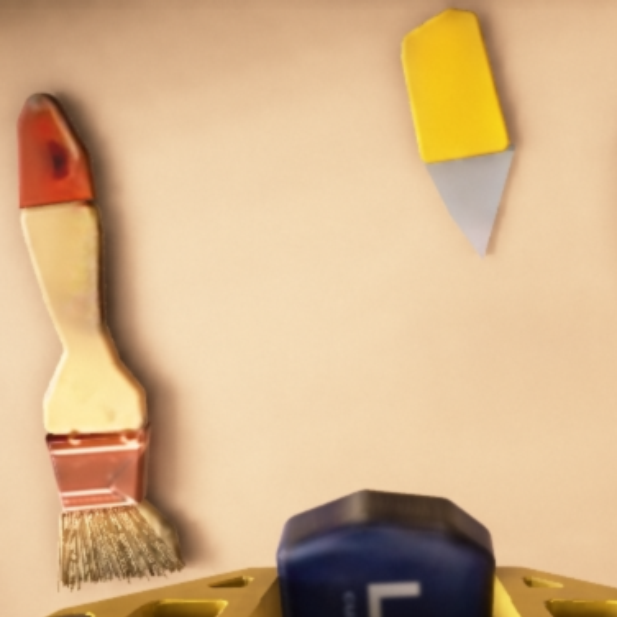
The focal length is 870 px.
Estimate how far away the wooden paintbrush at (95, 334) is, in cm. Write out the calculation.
True size ≈ 16.1 cm
Opposite edges: (74, 124), (120, 574)
Size in the image = √((120 − 74)² + (574 − 124)²) = 452 px
Distance = focal length × true size / size in the image = 870 × 16.1 / 452 = 31.0 cm
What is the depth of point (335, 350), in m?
0.308
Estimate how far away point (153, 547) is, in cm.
32.4
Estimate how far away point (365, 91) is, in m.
0.276
